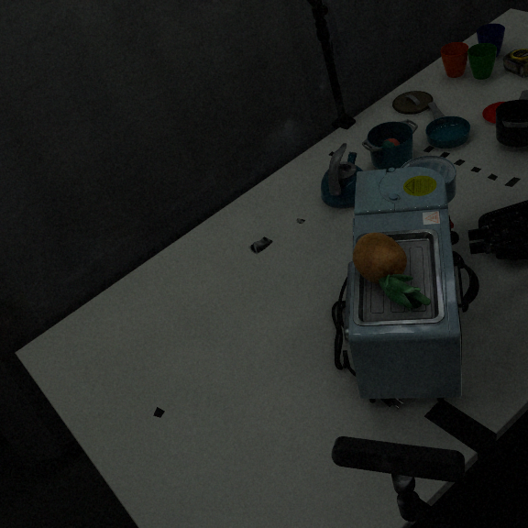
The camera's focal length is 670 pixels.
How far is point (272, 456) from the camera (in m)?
1.231
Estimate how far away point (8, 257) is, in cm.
178.3
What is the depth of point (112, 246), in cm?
196.7
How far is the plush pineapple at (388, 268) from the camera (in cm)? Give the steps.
Physical span ≈ 16.1 cm
Edge pixels: (359, 239), (425, 305)
Apparent span = sqrt((425 - 359)^2 + (305 - 239)^2) = 93 px
Depth = focal length * physical span / apparent span = 670 * 16.1 / 93 = 116.0 cm
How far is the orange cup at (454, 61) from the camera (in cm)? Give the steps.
Physical span ≈ 10.4 cm
Edge pixels: (454, 42), (454, 77)
Apparent span = 77 - 42 = 35 px
Depth = focal length * physical span / apparent span = 670 * 10.4 / 35 = 199.1 cm
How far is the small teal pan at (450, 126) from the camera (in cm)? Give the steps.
Physical span ≈ 10.7 cm
Edge pixels: (428, 124), (470, 128)
Apparent span = sqrt((470 - 428)^2 + (128 - 124)^2) = 42 px
Depth = focal length * physical span / apparent span = 670 * 10.7 / 42 = 170.7 cm
